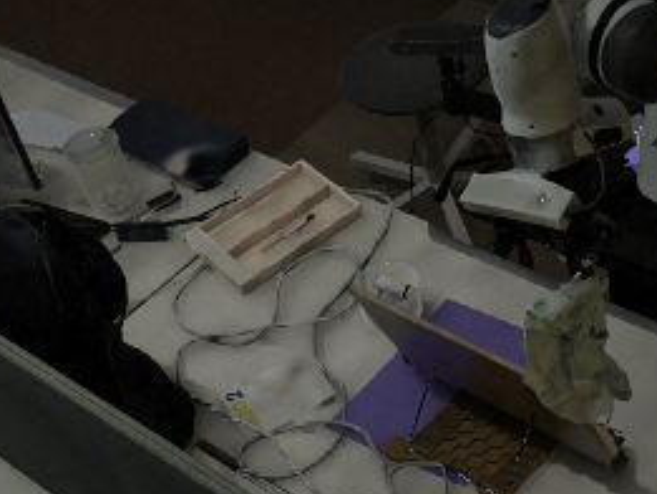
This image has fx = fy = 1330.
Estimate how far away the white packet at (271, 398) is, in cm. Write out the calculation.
Actual span ≈ 15.8 cm
Opposite edges: (236, 416), (322, 373)
Span in the image = √((322 − 236)² + (416 − 373)²) = 96 px
Depth = focal length × actual span ÷ span in the image = 1330 × 15.8 ÷ 96 = 218.9 cm
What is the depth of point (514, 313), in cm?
220.0
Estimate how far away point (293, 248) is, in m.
2.39
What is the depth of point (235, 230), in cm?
247.6
